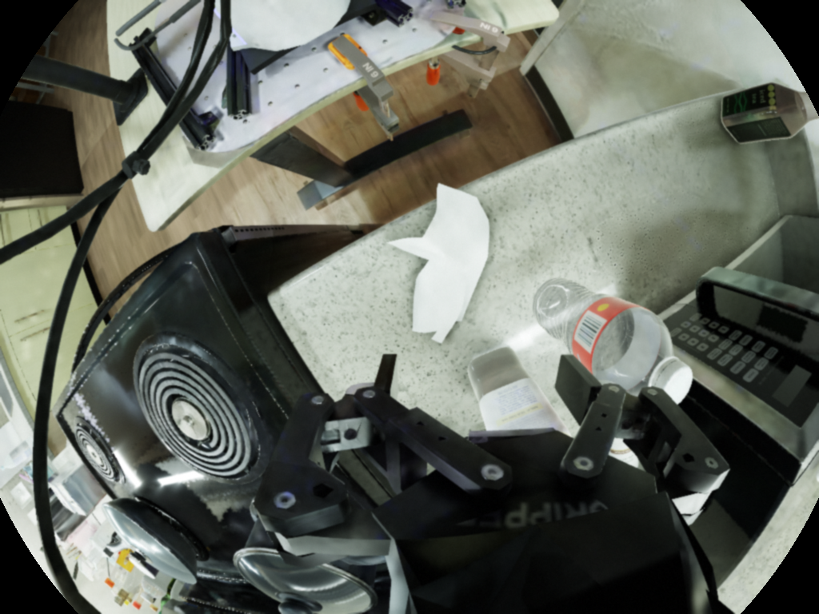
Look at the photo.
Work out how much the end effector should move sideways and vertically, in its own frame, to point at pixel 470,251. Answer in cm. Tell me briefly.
Shift 1.6 centimetres to the right and 4.6 centimetres up.
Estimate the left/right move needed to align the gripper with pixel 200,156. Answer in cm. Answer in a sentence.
To line the gripper up with pixel 200,156, it needs to move 33.4 centimetres to the left.
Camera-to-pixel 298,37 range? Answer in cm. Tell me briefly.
Looking through the camera, pixel 298,37 is about 24.0 centimetres away.
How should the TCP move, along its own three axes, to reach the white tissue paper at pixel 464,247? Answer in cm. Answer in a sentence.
It's 0.9 centimetres to the right, 5.0 centimetres up and 14.9 centimetres forward.
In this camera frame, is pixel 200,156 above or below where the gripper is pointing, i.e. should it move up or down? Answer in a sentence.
In this camera frame, the fingers aim at pixel 200,156 once they move up.
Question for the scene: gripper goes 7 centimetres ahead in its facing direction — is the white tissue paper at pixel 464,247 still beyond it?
Yes.
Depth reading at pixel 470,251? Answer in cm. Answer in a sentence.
By my estimate, pixel 470,251 is 29.8 centimetres from the camera.
